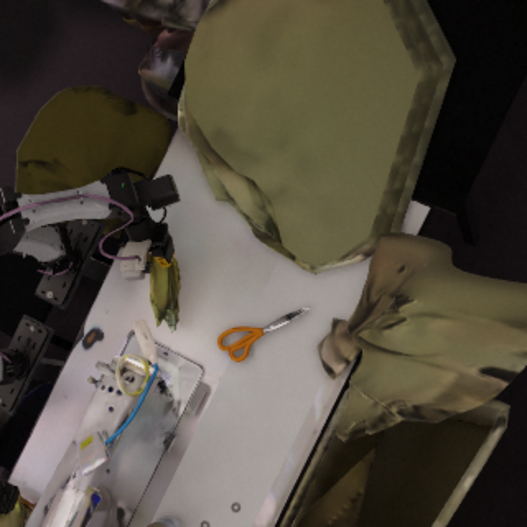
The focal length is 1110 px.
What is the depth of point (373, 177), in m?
2.204
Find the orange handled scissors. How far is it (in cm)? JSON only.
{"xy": [259, 331], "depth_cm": 225.9}
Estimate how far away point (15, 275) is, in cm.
285.3
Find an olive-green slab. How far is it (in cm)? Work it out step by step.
Location: (317, 149)
Opposite edges: (202, 131), (401, 131)
Size in pixels = 401 − 202 = 199 px
Actual size ≈ 40.8 cm
Depth = focal length × actual size ÷ size in pixels = 1110 × 40.8 ÷ 199 = 227.6 cm
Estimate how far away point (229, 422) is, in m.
2.266
